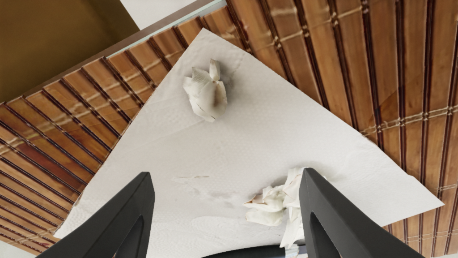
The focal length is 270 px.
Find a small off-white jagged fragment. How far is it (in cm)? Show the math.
Location: (209, 96)
Edge pixels: (198, 68), (219, 116)
Size in the image = √((219 − 198)² + (116 − 68)²) = 52 px
True size ≈ 2.4 cm
Distance from the camera = focal length × true size / size in the image = 270 × 2.4 / 52 = 12.5 cm
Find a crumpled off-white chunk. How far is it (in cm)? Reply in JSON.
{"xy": [278, 196], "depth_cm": 18.0}
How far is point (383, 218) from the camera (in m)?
0.218
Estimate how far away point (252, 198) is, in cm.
19.2
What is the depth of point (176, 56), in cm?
12.2
